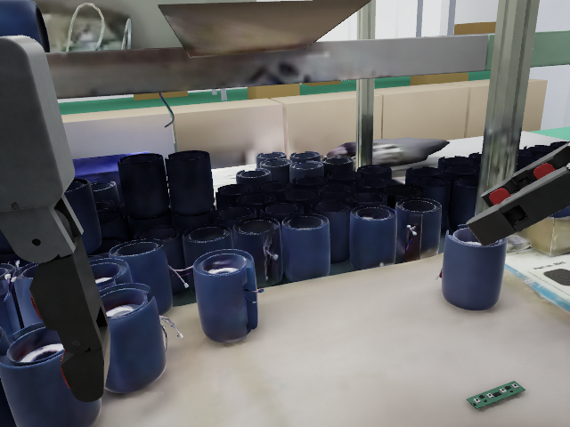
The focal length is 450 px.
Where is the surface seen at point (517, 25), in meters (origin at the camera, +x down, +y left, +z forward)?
(-0.310, -0.384, 0.742)

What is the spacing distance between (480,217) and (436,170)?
21.67 inches

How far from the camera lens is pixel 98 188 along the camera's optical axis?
1.124 metres

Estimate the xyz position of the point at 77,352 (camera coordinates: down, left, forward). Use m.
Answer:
(0.116, 0.173, 0.374)

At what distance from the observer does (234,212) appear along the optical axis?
94.6 centimetres

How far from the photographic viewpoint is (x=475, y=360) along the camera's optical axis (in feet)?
1.967

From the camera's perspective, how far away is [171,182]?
0.886 meters

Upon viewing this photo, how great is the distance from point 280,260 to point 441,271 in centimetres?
28.4

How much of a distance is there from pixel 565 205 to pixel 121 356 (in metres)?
0.572

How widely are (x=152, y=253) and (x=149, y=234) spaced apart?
0.482 feet

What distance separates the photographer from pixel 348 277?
0.827m

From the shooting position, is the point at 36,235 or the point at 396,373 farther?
the point at 396,373

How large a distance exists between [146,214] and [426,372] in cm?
59.0

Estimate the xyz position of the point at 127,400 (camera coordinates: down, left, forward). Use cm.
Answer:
(23.4, 19.6, 56.2)

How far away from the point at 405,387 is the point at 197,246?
0.404 m

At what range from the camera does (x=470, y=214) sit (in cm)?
100.2

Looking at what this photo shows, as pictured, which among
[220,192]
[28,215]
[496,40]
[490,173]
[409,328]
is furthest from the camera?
[220,192]

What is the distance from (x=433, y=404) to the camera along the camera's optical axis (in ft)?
1.746

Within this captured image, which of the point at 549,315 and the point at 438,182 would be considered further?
the point at 438,182

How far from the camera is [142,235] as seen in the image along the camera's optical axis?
2.723 ft

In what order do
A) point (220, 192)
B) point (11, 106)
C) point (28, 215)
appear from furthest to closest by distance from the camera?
point (220, 192) > point (28, 215) > point (11, 106)

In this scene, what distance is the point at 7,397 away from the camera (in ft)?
1.572

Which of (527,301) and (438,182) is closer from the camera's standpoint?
(527,301)
